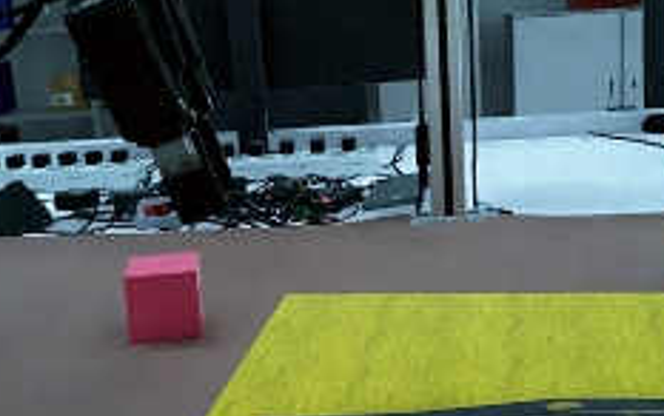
The pink cube @ (x=161, y=277) is how far from the camera? (in m) -> Approximately 0.806m.
Quick one: depth of the spot at (x=614, y=226)? (in m) -> Approximately 1.102m.
For the spot at (x=47, y=269) and the spot at (x=369, y=377), how much farther from the camera is the first? (in m) -> Approximately 0.562m.
need distance the spot at (x=47, y=269) to the pink cube @ (x=161, y=277)
(in m) -> Approximately 0.319m.
